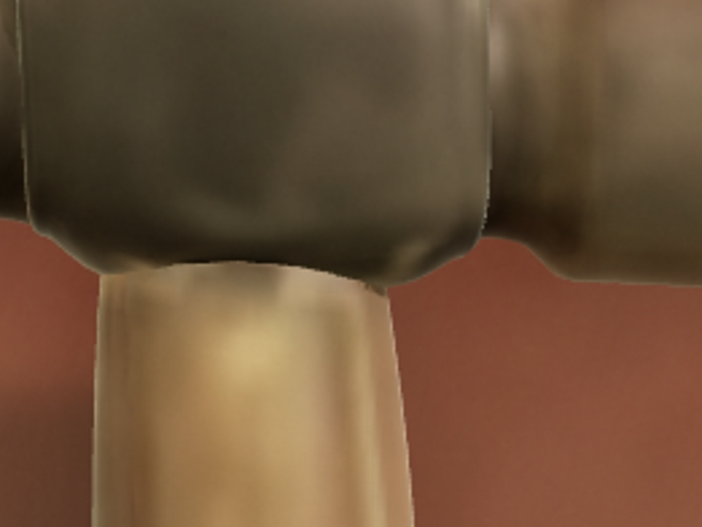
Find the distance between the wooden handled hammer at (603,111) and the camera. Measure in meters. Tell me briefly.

The distance from the camera to the wooden handled hammer at (603,111) is 0.166 m.

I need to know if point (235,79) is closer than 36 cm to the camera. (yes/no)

Yes.

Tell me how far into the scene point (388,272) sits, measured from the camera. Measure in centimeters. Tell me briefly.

The camera is separated from point (388,272) by 17.1 cm.

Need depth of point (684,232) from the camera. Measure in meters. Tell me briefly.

The z-distance from the camera to point (684,232) is 0.171 m.

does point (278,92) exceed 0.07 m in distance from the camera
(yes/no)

Yes.

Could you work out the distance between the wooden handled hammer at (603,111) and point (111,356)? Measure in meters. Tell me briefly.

The straight-line distance between the wooden handled hammer at (603,111) and point (111,356) is 0.040 m.

